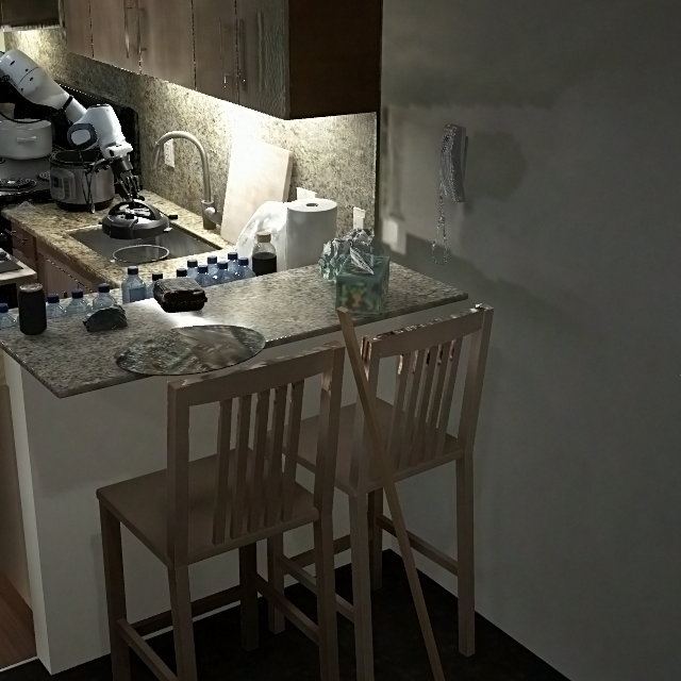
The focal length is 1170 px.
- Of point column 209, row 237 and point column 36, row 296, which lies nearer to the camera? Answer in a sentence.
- Looking at point column 209, row 237 and point column 36, row 296, the camera sits closer to point column 36, row 296.
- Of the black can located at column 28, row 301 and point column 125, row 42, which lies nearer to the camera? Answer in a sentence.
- Looking at the black can located at column 28, row 301 and point column 125, row 42, the camera sits closer to the black can located at column 28, row 301.
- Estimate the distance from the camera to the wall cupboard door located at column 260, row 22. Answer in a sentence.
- The distance between the lens and the wall cupboard door located at column 260, row 22 is 327 centimetres.
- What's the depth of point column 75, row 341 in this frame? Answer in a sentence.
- Seen from the camera, point column 75, row 341 lies at a depth of 293 centimetres.
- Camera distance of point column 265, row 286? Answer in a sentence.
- Point column 265, row 286 appears at a camera distance of 332 centimetres.
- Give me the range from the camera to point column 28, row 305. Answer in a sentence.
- Looking through the camera, point column 28, row 305 is about 291 centimetres away.
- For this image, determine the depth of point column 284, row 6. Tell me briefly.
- Point column 284, row 6 is at a depth of 315 centimetres.
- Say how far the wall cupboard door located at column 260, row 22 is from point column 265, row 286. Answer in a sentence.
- Point column 265, row 286 lies at a distance from the wall cupboard door located at column 260, row 22 of about 74 centimetres.
